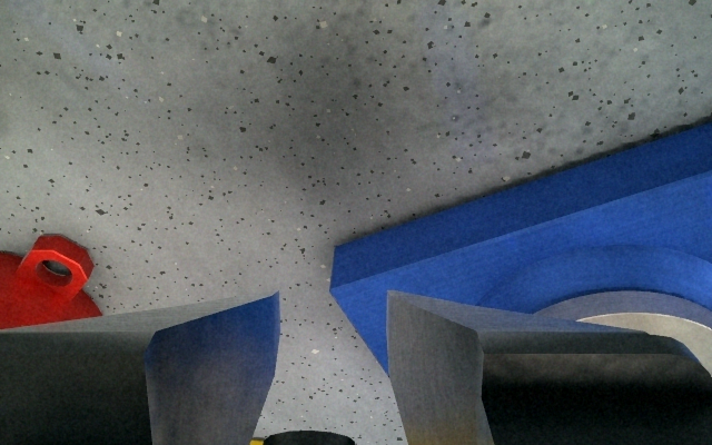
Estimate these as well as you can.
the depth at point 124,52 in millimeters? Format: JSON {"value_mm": 223}
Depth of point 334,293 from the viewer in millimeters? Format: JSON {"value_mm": 245}
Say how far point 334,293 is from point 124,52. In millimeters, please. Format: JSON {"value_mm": 95}
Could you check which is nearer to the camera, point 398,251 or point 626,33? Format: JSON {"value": "point 626,33"}
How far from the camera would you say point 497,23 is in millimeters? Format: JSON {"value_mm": 211}
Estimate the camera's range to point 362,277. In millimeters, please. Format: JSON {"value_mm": 242}
